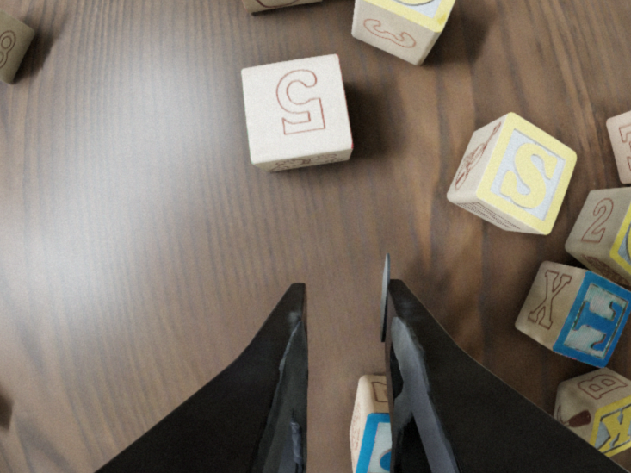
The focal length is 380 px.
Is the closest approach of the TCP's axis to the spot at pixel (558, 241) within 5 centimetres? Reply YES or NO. NO.
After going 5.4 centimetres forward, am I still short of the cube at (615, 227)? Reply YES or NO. NO.
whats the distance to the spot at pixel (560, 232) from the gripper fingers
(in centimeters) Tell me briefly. I estimate 10.3 centimetres.
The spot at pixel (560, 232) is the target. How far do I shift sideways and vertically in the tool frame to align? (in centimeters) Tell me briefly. You'd move 9.0 centimetres to the right and 1.5 centimetres down.
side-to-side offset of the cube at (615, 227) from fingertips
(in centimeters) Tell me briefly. Approximately 9.7 centimetres to the right.
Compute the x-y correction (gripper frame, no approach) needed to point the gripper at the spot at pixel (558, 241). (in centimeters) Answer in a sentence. The gripper should go 8.8 centimetres to the right and 1.8 centimetres down.
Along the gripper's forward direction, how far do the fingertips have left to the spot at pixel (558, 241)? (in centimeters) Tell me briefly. About 4.6 centimetres.
